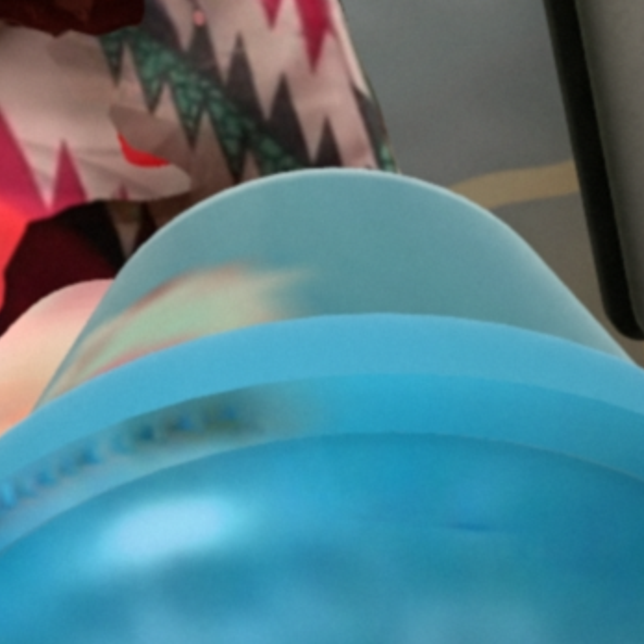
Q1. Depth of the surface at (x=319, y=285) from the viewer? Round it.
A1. ~4 in

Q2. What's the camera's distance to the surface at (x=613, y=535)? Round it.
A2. ~3 in

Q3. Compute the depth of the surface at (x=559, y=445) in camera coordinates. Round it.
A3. ~3 in

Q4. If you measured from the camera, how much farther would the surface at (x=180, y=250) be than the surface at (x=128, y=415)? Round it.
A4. ~2 in

